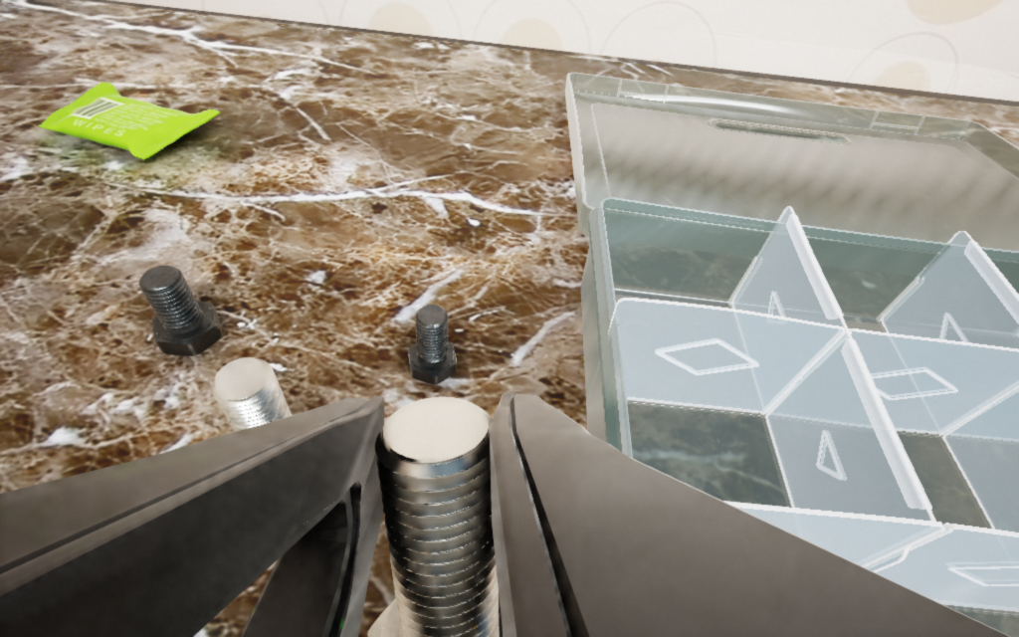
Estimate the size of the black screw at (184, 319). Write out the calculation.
Real size: about 3.6 cm
Opposite edges: (169, 265), (194, 356)
Size in the image = sqrt((194 - 169)^2 + (356 - 265)^2) = 94 px
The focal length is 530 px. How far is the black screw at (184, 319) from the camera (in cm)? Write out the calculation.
Distance = focal length * real size / size in the image = 530 * 3.6 / 94 = 20.3 cm
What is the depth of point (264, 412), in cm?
14.9
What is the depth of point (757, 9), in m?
0.442
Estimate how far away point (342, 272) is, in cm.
24.3
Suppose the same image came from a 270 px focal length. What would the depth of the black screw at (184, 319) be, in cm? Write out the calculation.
Distance = focal length * real size / size in the image = 270 * 3.6 / 94 = 10.3 cm
